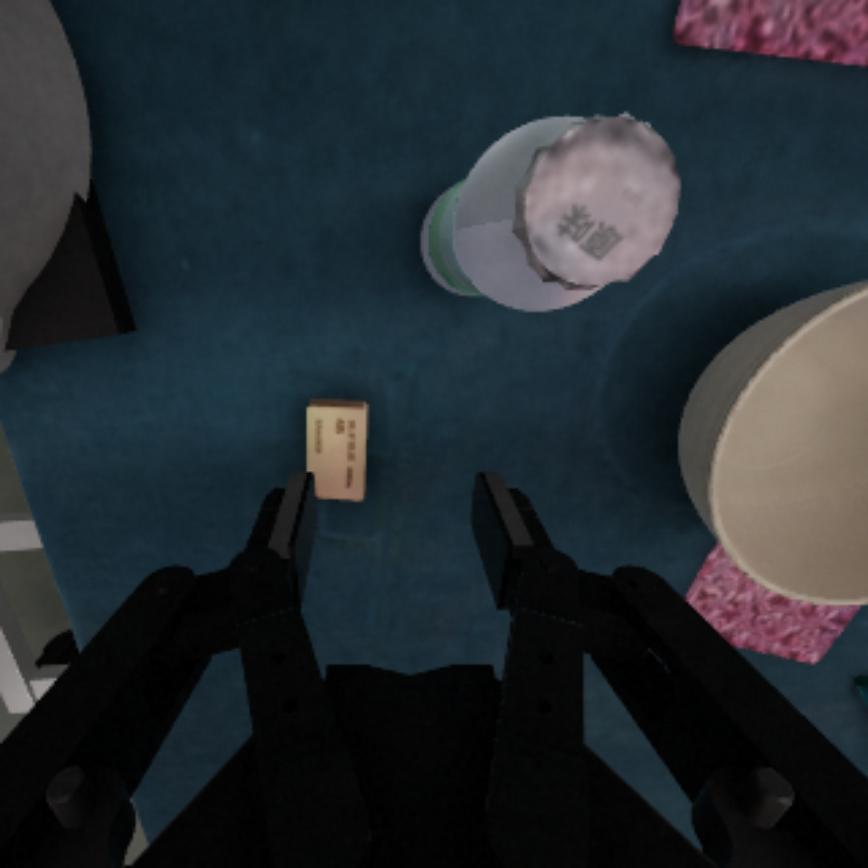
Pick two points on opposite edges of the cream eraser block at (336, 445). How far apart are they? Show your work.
Actual size ≈ 4.4 cm
Edges: (336, 399), (336, 498)
Size in the image = 498 - 399 = 99 px
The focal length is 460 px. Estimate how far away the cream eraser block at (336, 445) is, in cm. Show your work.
Depth = focal length * actual size / size in the image = 460 * 4.4 / 99 = 20.4 cm
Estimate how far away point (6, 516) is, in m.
0.876
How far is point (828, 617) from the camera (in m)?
0.233
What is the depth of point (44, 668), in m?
1.000
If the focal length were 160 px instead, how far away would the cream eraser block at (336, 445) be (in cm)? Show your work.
Depth = focal length * actual size / size in the image = 160 * 4.4 / 99 = 7.1 cm
